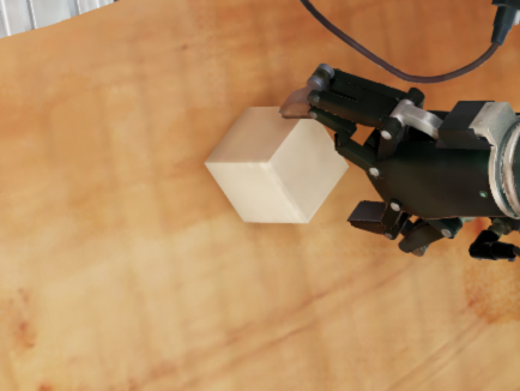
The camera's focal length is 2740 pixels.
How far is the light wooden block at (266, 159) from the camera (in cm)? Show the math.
Real size: about 8.6 cm
Endpoints: (228, 130), (322, 203)
Size in pixels = sqrt((322 - 228)^2 + (203 - 130)^2) = 119 px
Distance = focal length * real size / size in pixels = 2740 * 8.6 / 119 = 198.0 cm
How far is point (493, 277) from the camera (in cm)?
215.2
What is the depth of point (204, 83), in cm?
191.7
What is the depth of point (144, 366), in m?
1.881
